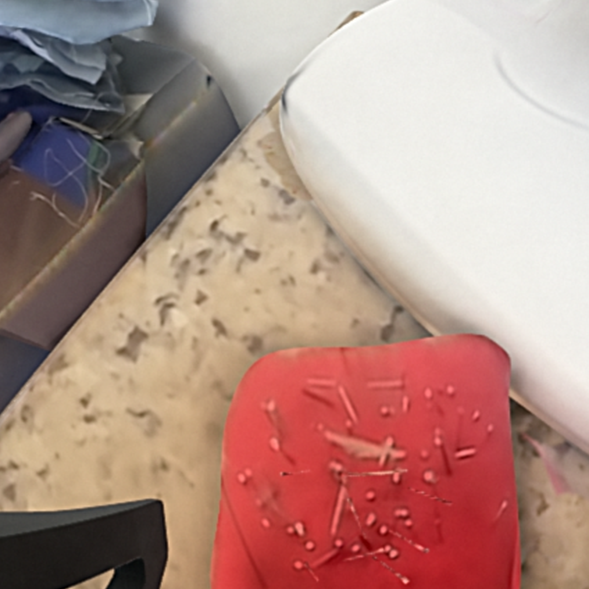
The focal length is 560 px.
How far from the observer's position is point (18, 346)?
1.240ft

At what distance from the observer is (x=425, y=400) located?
14.7cm

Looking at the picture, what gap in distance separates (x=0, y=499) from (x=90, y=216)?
0.215m

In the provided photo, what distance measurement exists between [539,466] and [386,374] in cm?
6.1

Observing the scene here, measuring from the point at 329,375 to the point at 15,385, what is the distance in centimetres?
32.3

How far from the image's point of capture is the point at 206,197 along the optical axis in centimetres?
23.0

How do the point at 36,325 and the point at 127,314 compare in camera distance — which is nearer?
the point at 127,314

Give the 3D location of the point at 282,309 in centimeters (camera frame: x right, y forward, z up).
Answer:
(-0.4, 20.0, -0.5)

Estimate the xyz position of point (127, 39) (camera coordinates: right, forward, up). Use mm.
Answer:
(-170, 491, 242)

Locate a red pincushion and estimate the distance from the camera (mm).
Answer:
(318, 488), 134 mm

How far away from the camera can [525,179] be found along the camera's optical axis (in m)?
0.167

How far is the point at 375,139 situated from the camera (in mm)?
195

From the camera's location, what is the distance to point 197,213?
0.226 meters

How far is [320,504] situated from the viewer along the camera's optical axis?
13.2 centimetres

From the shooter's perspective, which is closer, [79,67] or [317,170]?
[317,170]

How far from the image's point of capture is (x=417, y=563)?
12.7 cm

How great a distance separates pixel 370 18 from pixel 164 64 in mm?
271

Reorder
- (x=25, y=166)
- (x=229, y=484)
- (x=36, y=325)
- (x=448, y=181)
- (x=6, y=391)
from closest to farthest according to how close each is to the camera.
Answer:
(x=229, y=484), (x=448, y=181), (x=36, y=325), (x=25, y=166), (x=6, y=391)
